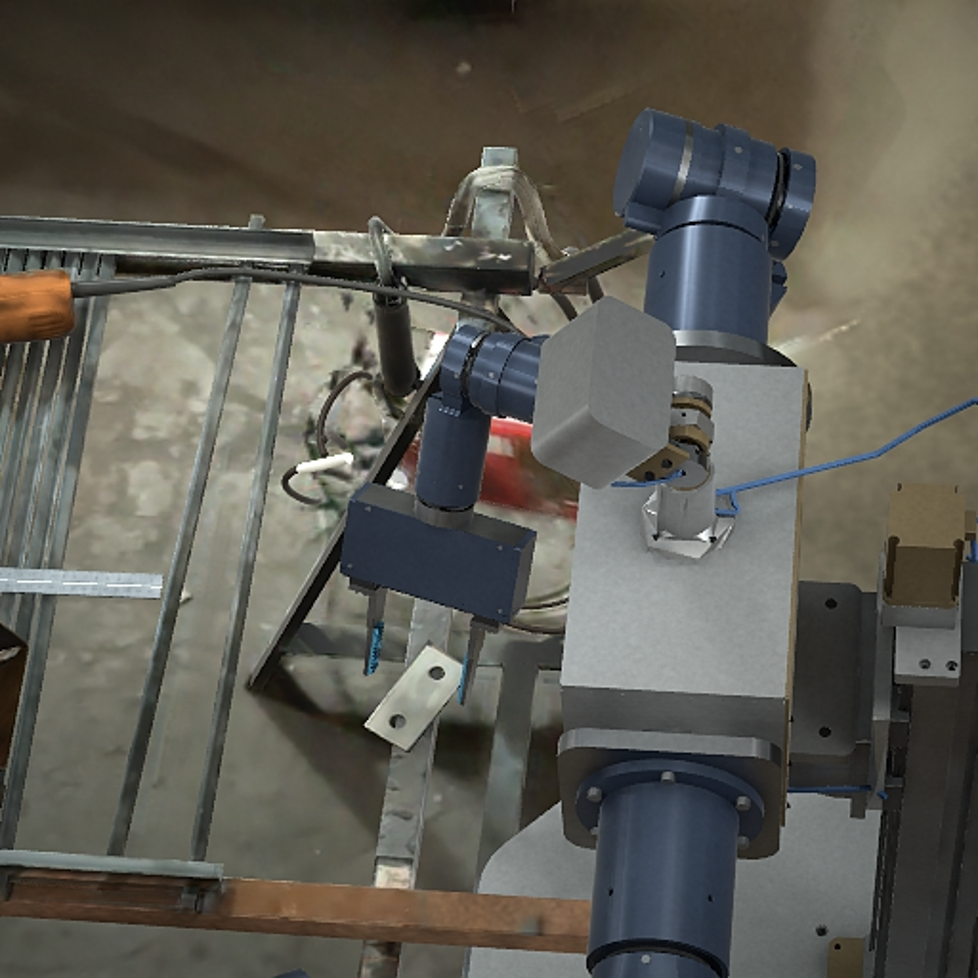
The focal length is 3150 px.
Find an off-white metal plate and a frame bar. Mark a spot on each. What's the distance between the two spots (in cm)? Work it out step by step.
Off-white metal plate: at (421, 696), depth ≈ 280.5 cm
Frame bar: at (505, 264), depth ≈ 301.7 cm
Offset across the image ≈ 40.6 cm
Depth offset = 301.7 - 280.5 = 21.2 cm
Distance = sqrt(offset across the image^2 + depth offset^2) = sqrt(40.6^2 + 21.2^2) = 45.8 cm
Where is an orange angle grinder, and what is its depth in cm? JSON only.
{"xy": [42, 295], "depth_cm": 294.4}
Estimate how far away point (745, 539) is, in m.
2.33
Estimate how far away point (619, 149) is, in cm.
420.1
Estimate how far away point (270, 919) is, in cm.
266.4
